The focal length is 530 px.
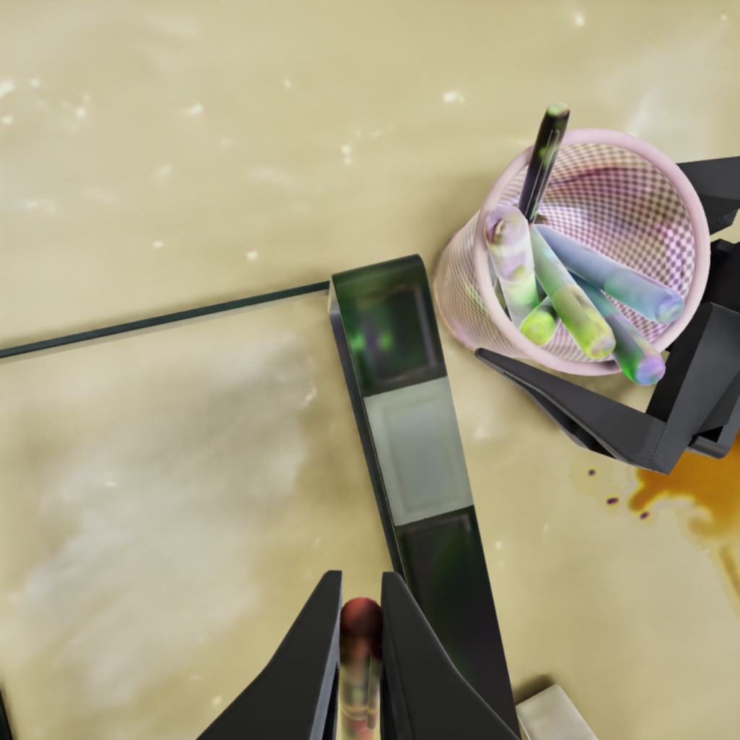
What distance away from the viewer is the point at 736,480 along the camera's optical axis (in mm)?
309

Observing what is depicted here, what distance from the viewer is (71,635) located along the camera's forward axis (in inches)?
10.97

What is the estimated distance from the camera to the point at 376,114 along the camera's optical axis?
0.930 ft

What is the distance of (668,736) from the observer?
31.0cm

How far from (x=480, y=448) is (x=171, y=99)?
245 mm

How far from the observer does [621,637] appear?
0.31 m

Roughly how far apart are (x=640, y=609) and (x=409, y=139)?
11.57 inches

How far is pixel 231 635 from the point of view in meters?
0.29

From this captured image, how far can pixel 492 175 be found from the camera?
0.29 meters

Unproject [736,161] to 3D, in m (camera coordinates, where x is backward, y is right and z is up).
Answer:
(-0.211, 0.145, 0.083)

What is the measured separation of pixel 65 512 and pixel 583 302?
268 mm

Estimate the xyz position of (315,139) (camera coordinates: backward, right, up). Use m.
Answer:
(-0.281, -0.029, 0.121)

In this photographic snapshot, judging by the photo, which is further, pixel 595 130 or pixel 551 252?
pixel 551 252

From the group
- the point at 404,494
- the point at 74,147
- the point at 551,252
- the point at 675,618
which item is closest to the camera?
the point at 404,494

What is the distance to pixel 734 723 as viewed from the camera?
0.31m

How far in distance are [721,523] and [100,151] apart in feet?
1.30

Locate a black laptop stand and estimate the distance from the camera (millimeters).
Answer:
(374, 340), 146 millimeters

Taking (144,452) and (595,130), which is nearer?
(595,130)
